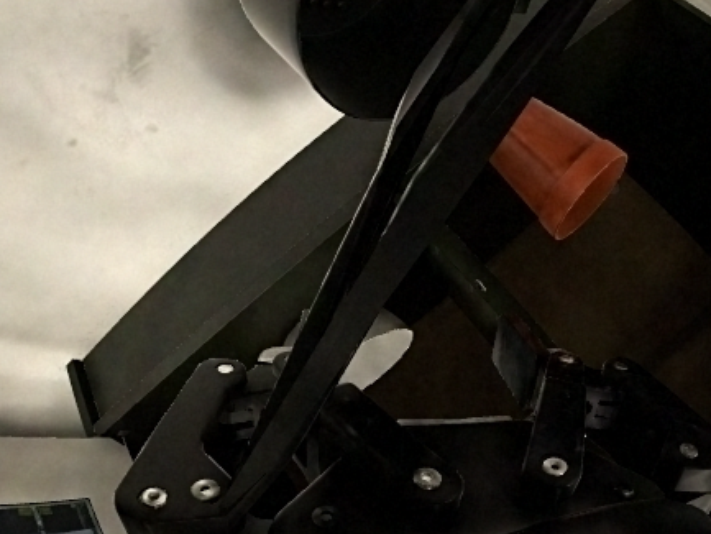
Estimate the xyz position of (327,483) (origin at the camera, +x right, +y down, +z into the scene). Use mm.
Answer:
(-5, 42, 74)

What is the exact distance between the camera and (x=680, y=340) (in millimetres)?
391

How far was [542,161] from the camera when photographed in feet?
0.775

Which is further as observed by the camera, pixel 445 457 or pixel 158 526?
pixel 445 457

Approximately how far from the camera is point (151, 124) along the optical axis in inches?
8.48

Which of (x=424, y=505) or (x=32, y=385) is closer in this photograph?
(x=424, y=505)

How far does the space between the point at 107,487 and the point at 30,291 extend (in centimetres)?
14.8

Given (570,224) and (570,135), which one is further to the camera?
(570,224)

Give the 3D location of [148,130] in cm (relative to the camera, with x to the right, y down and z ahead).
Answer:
(-11.9, -7.8, 21.7)

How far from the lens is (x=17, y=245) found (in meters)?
0.207

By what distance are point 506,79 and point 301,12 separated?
22.5cm

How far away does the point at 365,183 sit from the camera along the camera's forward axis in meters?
0.276

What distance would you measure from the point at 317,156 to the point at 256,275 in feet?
0.308

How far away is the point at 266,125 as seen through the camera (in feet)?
0.880

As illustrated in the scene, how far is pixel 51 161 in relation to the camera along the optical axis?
7.44 inches

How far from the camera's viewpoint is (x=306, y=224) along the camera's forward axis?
28.0 cm

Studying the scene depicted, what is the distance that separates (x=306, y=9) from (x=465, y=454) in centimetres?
23.3
